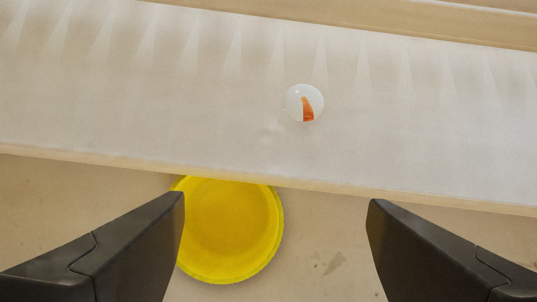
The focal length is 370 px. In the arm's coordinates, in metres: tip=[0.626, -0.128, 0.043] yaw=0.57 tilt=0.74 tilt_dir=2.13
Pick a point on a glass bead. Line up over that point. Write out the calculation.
Glass bead: pixel (300, 105)
Spot straight below the gripper: (262, 248)
Offset right in the picture ≈ 0.011 m
Offset up in the picture ≈ 0.051 m
Picture right, in the arm's axes = (cos(yaw), sin(yaw)) = (cos(0.57), sin(0.57)) = (0.842, 0.540)
Picture up, in the arm's axes = (-sin(yaw), cos(yaw)) = (-0.540, 0.842)
Move = offset right · picture right + offset up · picture up = 0.011 · (0.842, 0.540) + 0.051 · (-0.540, 0.842) = (-0.018, 0.049) m
Target = tip + move = (0.626, -0.128) + (-0.018, 0.049) = (0.608, -0.079) m
Length of the move = √((-0.018)² + 0.049²) = 0.052 m
Lined up before moving (within 0.02 m)? 0.052 ≥ 0.02, so no
